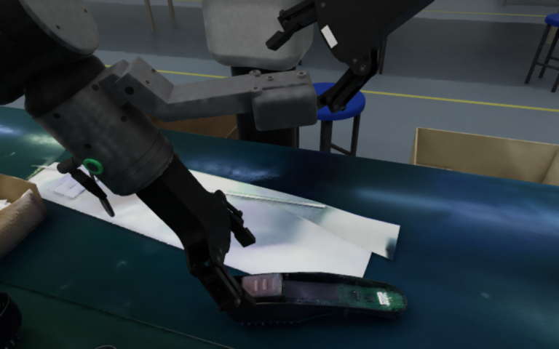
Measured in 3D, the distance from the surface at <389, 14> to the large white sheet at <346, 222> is 31cm.
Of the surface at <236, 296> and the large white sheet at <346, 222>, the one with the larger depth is the large white sheet at <346, 222>.
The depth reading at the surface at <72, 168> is 28cm.
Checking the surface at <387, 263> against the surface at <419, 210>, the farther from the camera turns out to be the surface at <419, 210>.
